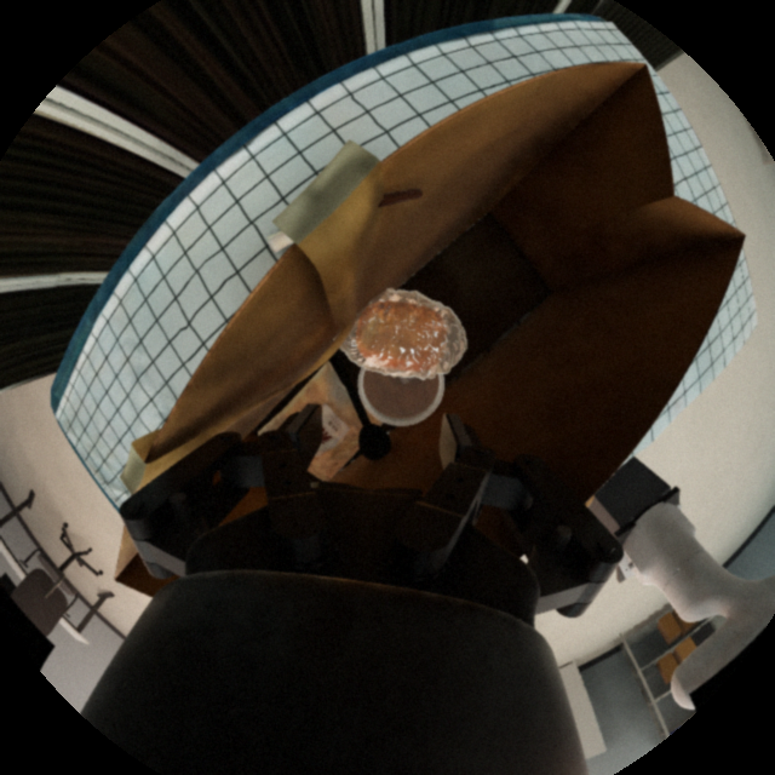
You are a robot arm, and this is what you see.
Up/down to aim the gripper at the black spoon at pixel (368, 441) (camera frame): down
gripper advance to level with the black spoon (cm): 14
the black spoon offset from gripper (L/R) (cm; use signs: + is right): -2
